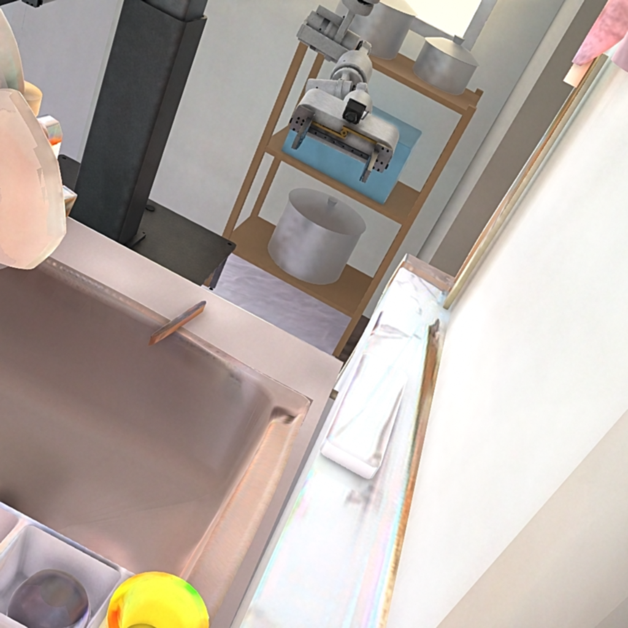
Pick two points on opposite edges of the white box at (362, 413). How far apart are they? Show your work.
Actual size ≈ 5.5 cm
Endpoints: (339, 403), (392, 427)
Apparent size = sqrt((392 - 339)^2 + (427 - 403)^2) = 58 px
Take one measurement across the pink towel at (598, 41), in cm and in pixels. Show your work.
Actual size ≈ 2.7 cm
Endpoints: (587, 35), (609, 48)
Apparent size = sqrt((609 - 587)^2 + (48 - 35)^2) = 26 px
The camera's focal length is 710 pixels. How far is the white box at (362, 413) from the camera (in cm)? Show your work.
Distance from the camera = focal length * actual size / apparent size = 710 * 5.5 / 58 = 67.3 cm
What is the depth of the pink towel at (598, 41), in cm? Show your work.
Distance from the camera = focal length * actual size / apparent size = 710 * 2.7 / 26 = 73.7 cm
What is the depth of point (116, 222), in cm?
169.6
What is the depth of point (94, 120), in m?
1.59
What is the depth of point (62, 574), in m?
0.46
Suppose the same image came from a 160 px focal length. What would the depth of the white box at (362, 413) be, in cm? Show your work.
Distance from the camera = focal length * actual size / apparent size = 160 * 5.5 / 58 = 15.2 cm
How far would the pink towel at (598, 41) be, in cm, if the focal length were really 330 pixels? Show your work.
Distance from the camera = focal length * actual size / apparent size = 330 * 2.7 / 26 = 34.3 cm
